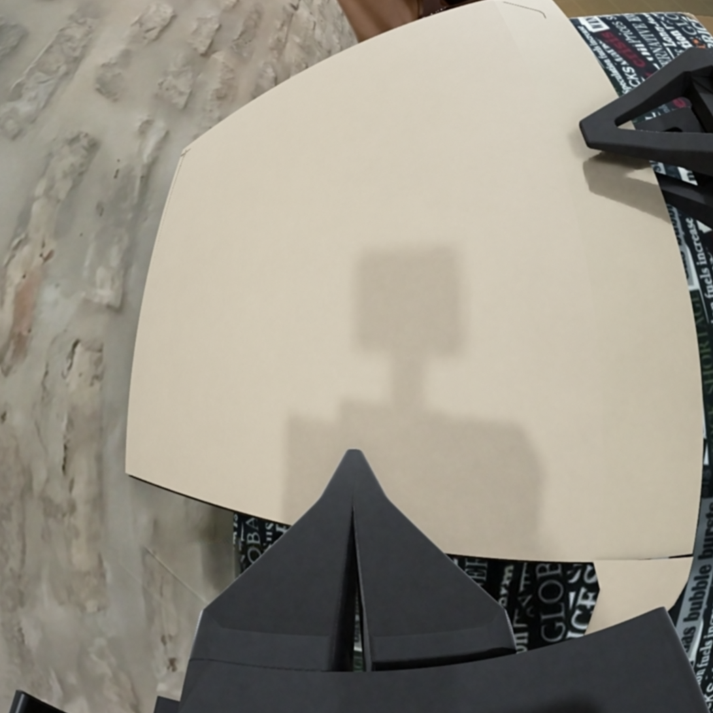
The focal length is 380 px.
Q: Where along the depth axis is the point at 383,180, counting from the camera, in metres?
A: Roughly 0.182 metres.
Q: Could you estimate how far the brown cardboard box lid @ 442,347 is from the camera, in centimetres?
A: About 15.0 centimetres.
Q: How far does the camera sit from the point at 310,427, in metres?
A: It's roughly 0.176 metres from the lens.
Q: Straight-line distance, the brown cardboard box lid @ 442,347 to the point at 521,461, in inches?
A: Best guess: 2.2 inches.
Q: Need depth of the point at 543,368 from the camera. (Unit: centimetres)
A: Close to 12.7 centimetres.
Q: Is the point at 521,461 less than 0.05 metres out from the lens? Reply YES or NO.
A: NO.
